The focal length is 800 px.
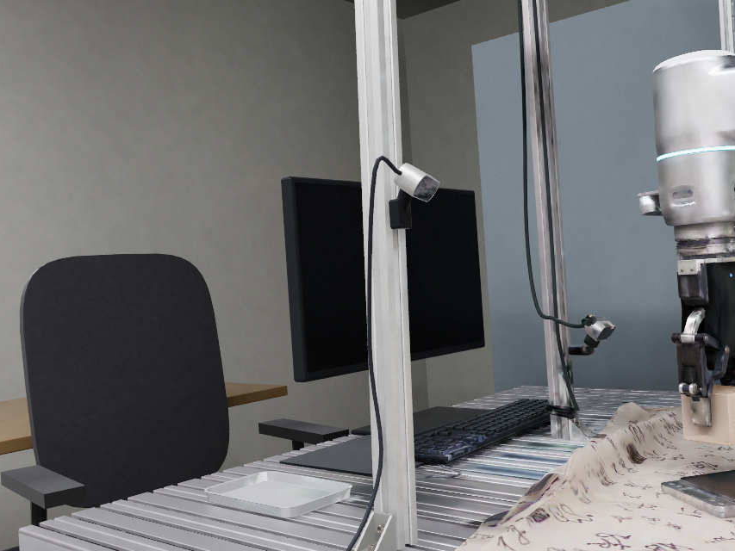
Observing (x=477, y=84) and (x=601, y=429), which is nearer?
(x=601, y=429)

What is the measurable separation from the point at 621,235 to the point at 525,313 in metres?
0.293

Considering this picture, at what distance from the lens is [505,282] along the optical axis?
1.915 meters

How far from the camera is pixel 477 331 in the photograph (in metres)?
1.656

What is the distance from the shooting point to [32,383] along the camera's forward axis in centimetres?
168.3

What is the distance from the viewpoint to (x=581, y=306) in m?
1.795

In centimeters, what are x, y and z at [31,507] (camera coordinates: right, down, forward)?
(-61.5, 42.5, 145.9)

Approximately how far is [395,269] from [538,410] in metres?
0.678

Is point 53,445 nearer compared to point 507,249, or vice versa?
point 53,445

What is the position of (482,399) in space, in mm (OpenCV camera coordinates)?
(244, 262, 1699)

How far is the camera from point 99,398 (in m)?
1.765

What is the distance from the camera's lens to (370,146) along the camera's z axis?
82.2 cm

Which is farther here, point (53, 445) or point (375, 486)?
point (53, 445)

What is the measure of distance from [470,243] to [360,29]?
879 millimetres

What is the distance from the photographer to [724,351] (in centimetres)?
93.3

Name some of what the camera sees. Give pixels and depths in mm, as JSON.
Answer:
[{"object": "black keyboard", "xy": [451, 447], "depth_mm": 1139}, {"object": "shallow white container", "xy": [264, 490], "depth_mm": 1042}]

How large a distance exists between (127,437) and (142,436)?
36mm

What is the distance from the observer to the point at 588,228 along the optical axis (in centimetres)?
177.7
